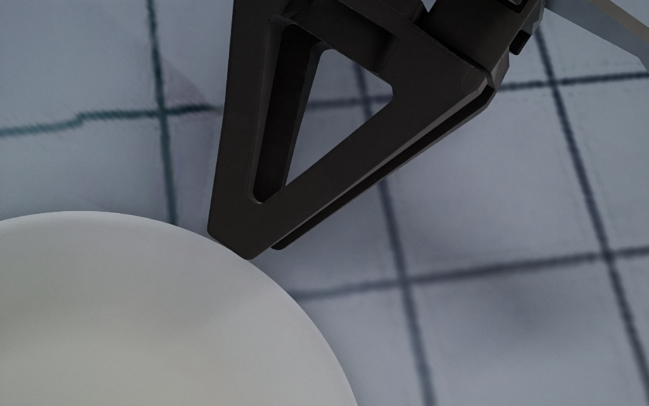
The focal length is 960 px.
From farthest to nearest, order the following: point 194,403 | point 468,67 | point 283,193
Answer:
point 194,403 > point 283,193 > point 468,67

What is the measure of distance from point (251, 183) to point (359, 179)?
30 millimetres

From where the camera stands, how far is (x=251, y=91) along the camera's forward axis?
24.1cm

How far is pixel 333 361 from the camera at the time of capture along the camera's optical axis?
0.262 metres

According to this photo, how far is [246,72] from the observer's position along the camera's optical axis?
0.787 feet

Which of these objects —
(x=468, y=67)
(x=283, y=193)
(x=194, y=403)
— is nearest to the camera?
(x=468, y=67)

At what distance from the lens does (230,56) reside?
0.240 meters

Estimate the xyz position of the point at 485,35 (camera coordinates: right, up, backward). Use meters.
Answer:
(0.038, 0.039, -0.222)

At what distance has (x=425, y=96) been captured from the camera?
0.735ft

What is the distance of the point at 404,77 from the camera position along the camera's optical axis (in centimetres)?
22.5

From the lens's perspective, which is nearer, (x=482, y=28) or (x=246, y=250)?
(x=482, y=28)

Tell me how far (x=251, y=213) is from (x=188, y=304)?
4.2 centimetres

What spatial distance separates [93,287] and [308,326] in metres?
0.064

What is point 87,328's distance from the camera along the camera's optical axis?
276mm

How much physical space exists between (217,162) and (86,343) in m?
0.070

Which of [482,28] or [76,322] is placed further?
[76,322]

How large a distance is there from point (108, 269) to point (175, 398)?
0.042 metres

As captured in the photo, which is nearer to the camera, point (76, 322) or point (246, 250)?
point (246, 250)

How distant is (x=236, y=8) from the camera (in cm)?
23.5

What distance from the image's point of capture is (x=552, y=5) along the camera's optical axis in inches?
10.41

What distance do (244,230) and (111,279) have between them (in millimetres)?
50

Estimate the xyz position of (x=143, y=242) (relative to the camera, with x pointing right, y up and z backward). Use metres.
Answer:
(-0.052, -0.011, -0.274)

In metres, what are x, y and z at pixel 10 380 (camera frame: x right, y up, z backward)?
(-0.088, -0.050, -0.268)
